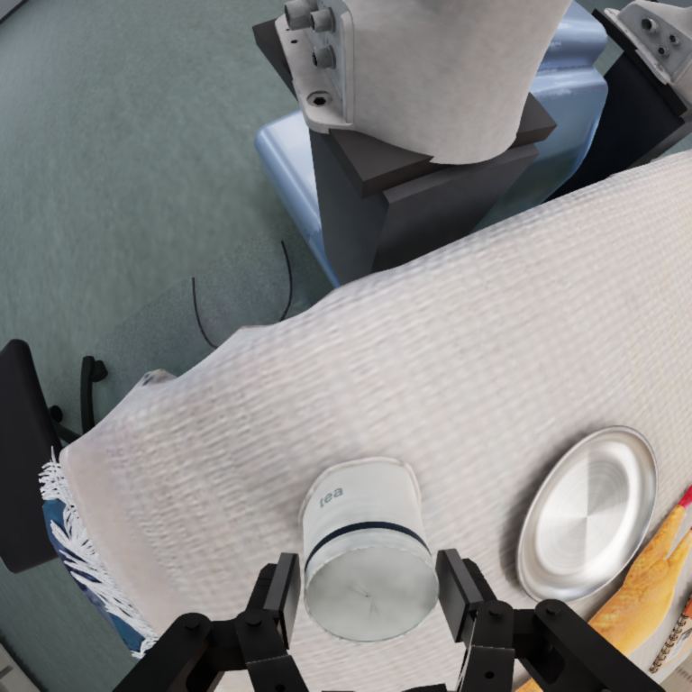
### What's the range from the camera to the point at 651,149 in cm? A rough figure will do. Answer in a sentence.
The point at 651,149 lies at roughly 31 cm from the camera.

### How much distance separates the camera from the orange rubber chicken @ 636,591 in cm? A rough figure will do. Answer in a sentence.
The camera is separated from the orange rubber chicken @ 636,591 by 15 cm.

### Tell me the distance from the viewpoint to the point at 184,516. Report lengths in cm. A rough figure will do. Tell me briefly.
The scene depth at the point at 184,516 is 18 cm.

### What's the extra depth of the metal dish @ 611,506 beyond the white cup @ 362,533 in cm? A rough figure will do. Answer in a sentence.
The metal dish @ 611,506 sits deeper in the scene than the white cup @ 362,533, by 7 cm.

